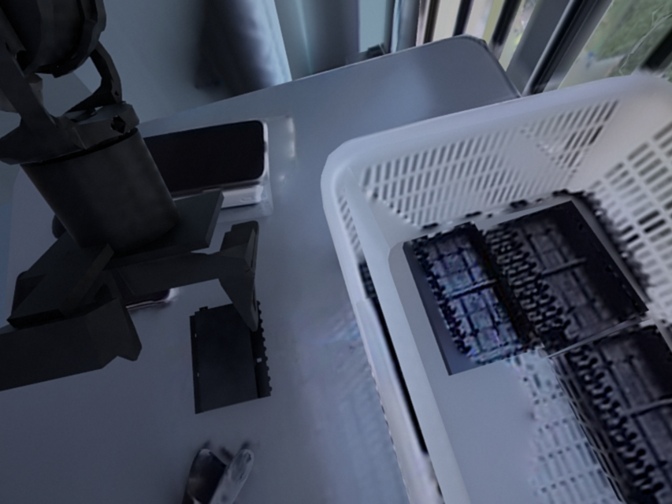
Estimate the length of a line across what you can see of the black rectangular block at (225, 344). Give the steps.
Physical span ≈ 9.0 cm
Opposite edges: (220, 305), (234, 404)
Span in pixels = √((234 - 220)² + (404 - 305)²) = 100 px
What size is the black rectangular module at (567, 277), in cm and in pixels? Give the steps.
Physical span ≈ 12.4 cm
Opposite edges: (534, 211), (595, 334)
Span in pixels = √((595 - 534)² + (334 - 211)²) = 137 px
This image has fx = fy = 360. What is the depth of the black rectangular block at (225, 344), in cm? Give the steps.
Depth = focal length · physical span / span in pixels = 360 · 9.0 / 100 = 32.4 cm
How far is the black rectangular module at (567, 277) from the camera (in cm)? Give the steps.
Depth = focal length · physical span / span in pixels = 360 · 12.4 / 137 = 32.6 cm
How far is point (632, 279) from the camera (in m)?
0.33
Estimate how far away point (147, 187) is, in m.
0.20
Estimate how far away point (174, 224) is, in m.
0.21
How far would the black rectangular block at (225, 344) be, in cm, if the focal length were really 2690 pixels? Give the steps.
Depth = focal length · physical span / span in pixels = 2690 · 9.0 / 100 = 242.1 cm
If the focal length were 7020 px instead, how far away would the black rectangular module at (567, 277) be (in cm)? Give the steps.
Depth = focal length · physical span / span in pixels = 7020 · 12.4 / 137 = 635.4 cm
